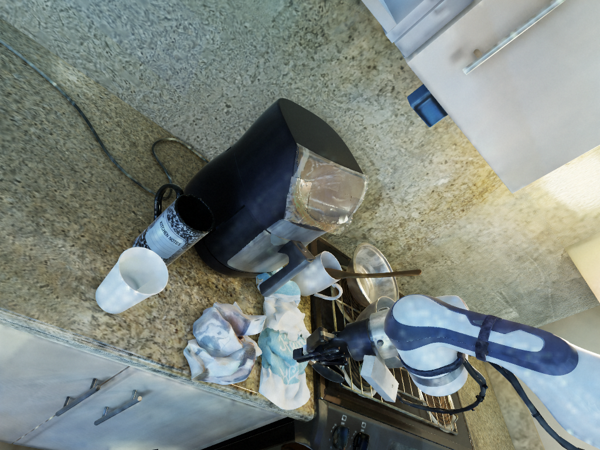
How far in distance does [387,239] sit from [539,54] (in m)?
0.83

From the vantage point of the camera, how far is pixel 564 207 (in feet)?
4.19

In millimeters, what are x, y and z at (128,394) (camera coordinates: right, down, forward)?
(-377, 372, 864)

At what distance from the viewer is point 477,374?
2.094ft

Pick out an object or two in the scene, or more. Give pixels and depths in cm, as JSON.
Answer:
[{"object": "stove control knob", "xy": [339, 436], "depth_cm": 93.0}, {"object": "brown spatula", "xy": [340, 273], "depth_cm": 107.9}, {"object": "white paper cup", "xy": [131, 277], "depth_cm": 71.3}, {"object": "black speckled mug", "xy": [167, 230], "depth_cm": 71.7}]

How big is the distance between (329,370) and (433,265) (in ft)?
2.36

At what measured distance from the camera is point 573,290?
1.62m

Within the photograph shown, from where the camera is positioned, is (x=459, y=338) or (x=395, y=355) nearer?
(x=459, y=338)

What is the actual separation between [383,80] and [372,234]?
55.6cm

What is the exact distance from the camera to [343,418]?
95.9 centimetres

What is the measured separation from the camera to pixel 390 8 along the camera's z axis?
2.147 ft

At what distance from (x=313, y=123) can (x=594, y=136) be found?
1.797 feet

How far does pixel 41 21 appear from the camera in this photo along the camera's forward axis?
2.795ft

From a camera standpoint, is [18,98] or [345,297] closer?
[18,98]

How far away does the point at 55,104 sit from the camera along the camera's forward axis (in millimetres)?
831

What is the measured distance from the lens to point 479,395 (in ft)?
2.27

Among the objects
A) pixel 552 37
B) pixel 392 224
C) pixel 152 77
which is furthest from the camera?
pixel 392 224

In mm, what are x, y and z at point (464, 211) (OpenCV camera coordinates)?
(540, -45, 1286)
